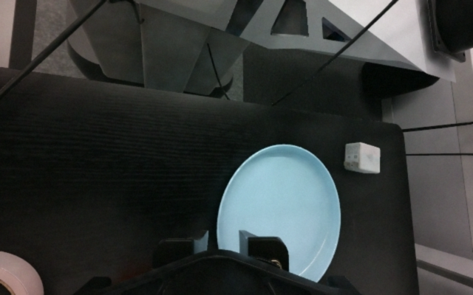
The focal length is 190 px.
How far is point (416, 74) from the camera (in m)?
1.13
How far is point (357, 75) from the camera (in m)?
1.46
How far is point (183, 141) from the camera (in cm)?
20.5
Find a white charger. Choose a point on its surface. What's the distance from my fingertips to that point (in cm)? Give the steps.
Where the fingertips would meet: pixel (225, 242), depth ≈ 17.7 cm
White charger: pixel (366, 156), depth ≈ 29.2 cm
Forward = object depth − fingertip depth = 29.2 − 17.7 = 11.5 cm
Right of the fingertips ≈ 21.3 cm
Down from the fingertips ≈ -7.6 cm
Straight-line distance = √(forward² + right² + down²) = √(11.5² + 21.3² + (-7.6)²) = 25.4 cm
